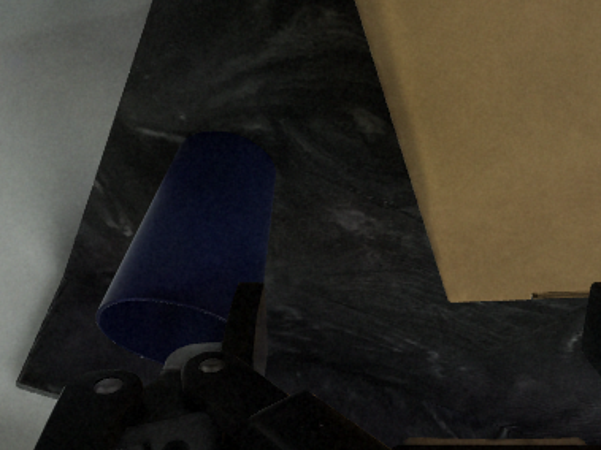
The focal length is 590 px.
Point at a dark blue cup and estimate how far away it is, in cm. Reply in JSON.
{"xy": [222, 219], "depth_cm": 29.9}
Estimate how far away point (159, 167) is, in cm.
37.4
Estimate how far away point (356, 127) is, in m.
0.321
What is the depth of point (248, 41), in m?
0.286
